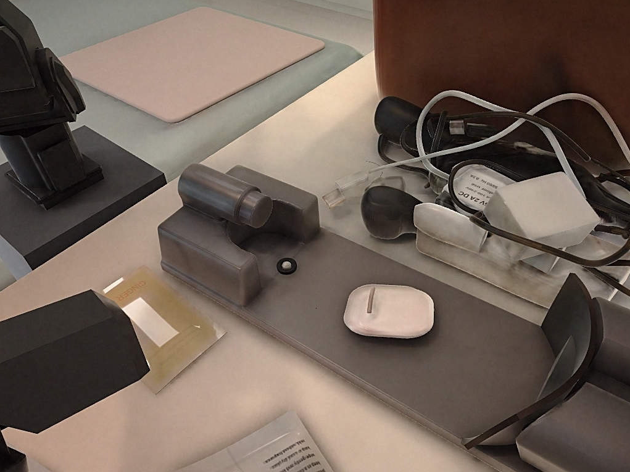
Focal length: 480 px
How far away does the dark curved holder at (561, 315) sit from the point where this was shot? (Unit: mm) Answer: 284
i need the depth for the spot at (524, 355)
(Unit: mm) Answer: 295
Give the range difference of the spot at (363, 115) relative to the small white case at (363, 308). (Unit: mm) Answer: 216
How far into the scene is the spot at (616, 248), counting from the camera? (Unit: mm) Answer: 329
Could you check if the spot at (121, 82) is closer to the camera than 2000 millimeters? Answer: yes
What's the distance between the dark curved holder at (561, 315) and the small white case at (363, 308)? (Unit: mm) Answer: 119
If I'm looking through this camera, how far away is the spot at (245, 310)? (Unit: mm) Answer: 325
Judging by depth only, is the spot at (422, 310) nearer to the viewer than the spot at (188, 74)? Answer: yes
